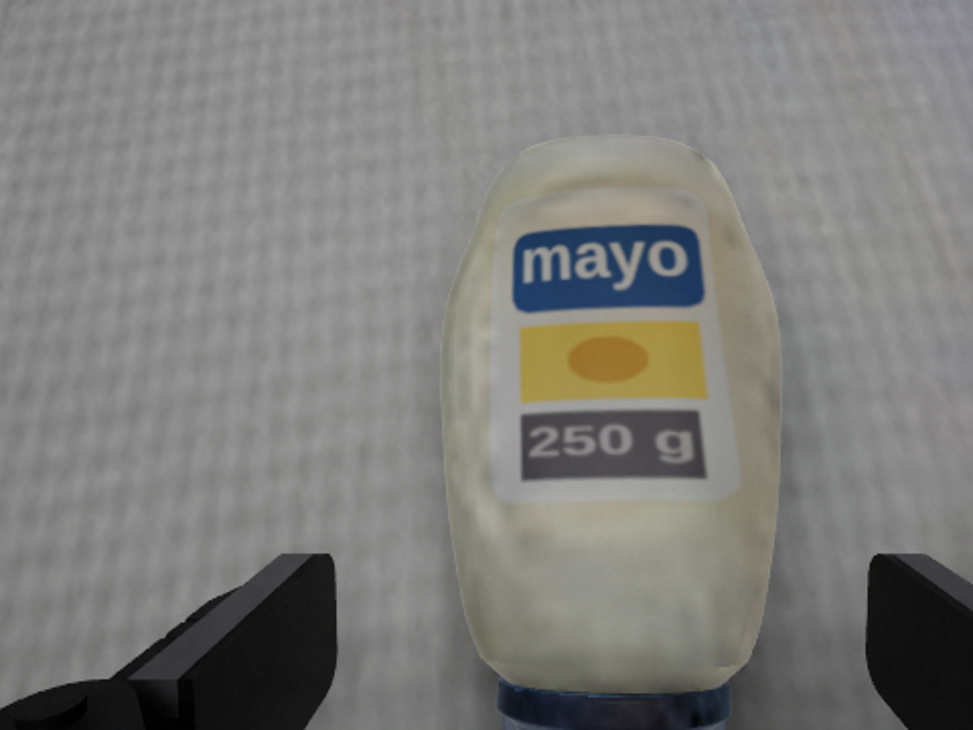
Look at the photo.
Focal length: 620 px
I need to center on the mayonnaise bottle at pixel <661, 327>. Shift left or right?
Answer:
Pretty sure it's right.
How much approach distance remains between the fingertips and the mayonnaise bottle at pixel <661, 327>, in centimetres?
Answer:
The mayonnaise bottle at pixel <661, 327>: 2 centimetres.
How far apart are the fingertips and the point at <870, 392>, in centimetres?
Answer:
Around 10 centimetres to the point at <870, 392>.
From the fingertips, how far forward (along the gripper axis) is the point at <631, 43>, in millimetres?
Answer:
The point at <631, 43> is 113 millimetres ahead.
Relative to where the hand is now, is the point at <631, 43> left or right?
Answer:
right
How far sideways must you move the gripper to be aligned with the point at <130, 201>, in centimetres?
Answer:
Looks like 14 centimetres left.
